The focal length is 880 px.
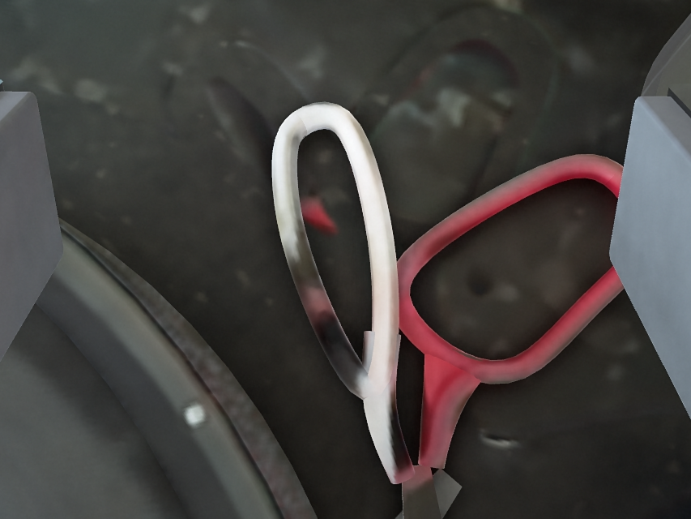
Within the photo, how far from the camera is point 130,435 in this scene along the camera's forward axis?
0.572ft

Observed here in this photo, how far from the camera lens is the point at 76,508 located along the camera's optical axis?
16.3 centimetres

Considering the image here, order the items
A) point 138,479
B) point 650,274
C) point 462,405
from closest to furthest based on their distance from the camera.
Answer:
point 650,274
point 138,479
point 462,405

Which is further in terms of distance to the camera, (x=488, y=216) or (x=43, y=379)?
(x=488, y=216)

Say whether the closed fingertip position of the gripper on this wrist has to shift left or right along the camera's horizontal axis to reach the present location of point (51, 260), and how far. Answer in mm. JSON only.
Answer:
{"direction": "left", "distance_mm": 28}

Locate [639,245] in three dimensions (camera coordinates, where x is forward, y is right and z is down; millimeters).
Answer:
(80, 27, -1)

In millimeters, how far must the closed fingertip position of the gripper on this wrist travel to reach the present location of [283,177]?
167

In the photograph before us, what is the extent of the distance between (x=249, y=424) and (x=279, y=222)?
6.9 centimetres

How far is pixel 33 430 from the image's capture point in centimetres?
16.7

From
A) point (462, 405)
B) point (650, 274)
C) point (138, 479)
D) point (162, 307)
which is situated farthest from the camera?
point (462, 405)

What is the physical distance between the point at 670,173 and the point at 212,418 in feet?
0.404

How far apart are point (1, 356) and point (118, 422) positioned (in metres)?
0.105

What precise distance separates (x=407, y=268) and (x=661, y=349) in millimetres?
175

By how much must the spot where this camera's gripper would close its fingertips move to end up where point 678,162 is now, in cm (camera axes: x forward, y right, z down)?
(-1.6, 2.8, 0.0)

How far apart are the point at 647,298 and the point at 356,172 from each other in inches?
7.05

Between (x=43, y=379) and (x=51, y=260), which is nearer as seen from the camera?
(x=51, y=260)

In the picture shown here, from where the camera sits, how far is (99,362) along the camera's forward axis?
0.179 metres

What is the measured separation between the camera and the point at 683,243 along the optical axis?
6.9 cm

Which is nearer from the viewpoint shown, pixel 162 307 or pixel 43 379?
pixel 43 379

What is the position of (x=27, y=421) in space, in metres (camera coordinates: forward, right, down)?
(0.167, -0.060, 0.031)

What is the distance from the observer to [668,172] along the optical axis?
0.072 m

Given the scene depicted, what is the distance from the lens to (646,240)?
0.254ft

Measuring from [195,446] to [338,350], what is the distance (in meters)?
0.068

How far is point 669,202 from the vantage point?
72 mm

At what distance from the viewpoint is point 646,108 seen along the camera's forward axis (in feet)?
0.256

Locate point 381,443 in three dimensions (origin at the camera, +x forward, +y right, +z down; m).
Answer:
(0.236, 0.010, 0.049)
